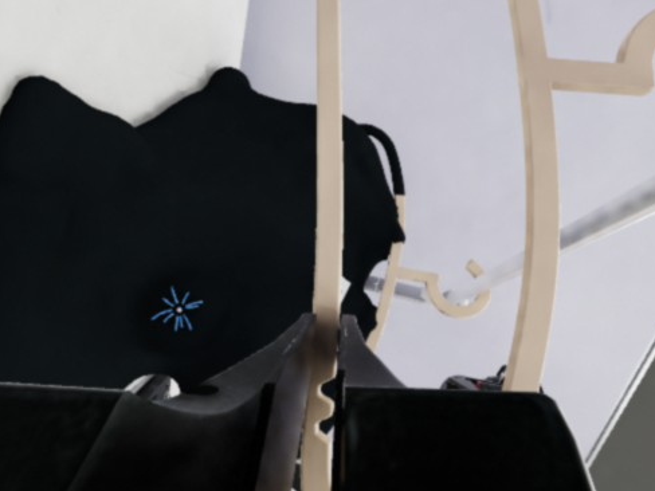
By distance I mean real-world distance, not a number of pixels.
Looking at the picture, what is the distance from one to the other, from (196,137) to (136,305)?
187mm

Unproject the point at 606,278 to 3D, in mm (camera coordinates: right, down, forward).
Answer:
(539, 63, 636)

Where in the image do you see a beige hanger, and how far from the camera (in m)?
[537, 281], 0.142 m

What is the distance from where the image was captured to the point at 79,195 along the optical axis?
302 millimetres

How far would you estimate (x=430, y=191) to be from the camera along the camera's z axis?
65.1cm

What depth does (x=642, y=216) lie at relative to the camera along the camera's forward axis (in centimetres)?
17.8

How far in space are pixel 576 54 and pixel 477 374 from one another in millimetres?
623

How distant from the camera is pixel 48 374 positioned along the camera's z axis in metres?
0.274

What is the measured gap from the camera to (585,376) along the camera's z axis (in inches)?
27.27

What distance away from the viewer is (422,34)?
59.0cm

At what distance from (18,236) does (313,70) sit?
1.685ft

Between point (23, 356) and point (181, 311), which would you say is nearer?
point (23, 356)

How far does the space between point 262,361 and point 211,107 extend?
42.6 centimetres

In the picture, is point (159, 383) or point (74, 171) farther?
point (159, 383)

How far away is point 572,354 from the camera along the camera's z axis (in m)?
0.686

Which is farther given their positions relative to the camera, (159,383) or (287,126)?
(159,383)

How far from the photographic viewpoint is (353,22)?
60.3cm

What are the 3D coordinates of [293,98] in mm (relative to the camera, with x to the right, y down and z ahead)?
(-56, -260, 651)
